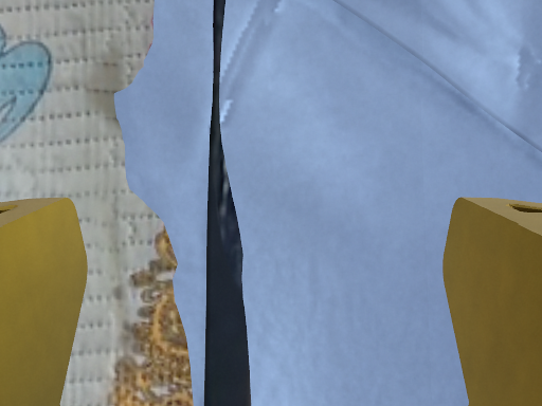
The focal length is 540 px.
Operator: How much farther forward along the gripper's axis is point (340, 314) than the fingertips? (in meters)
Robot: 0.104 m forward.
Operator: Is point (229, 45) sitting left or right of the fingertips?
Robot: I'd say left.
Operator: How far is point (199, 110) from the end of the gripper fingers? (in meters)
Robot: Estimated at 0.171 m.
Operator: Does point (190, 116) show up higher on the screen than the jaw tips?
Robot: Yes.
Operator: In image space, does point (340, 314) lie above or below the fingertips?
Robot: Point (340, 314) appears below the fingertips in the picture.
